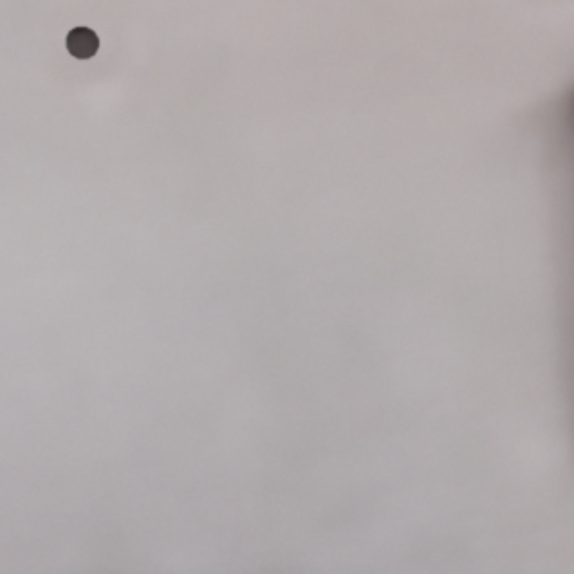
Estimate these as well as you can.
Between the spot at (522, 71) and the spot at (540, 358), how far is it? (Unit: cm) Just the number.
2.6
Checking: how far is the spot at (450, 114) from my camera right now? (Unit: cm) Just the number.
8.9
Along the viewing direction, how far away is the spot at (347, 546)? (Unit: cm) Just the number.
10.9
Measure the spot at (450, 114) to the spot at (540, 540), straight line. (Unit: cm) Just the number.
4.4
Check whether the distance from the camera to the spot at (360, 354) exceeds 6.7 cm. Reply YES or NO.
YES
